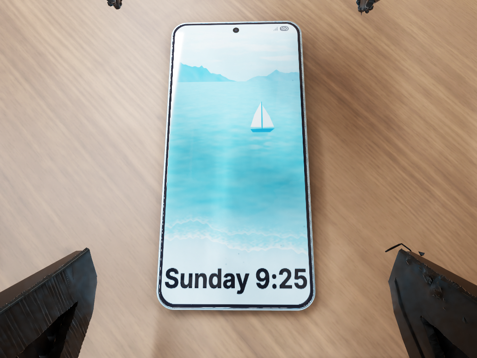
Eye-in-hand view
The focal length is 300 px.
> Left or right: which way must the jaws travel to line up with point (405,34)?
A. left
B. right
B
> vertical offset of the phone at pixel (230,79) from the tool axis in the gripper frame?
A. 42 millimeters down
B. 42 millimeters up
B
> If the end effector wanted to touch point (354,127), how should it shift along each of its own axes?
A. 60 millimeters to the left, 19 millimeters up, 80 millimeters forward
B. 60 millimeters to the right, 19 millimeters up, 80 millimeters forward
B
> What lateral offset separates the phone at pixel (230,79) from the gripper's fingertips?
5 millimeters to the left
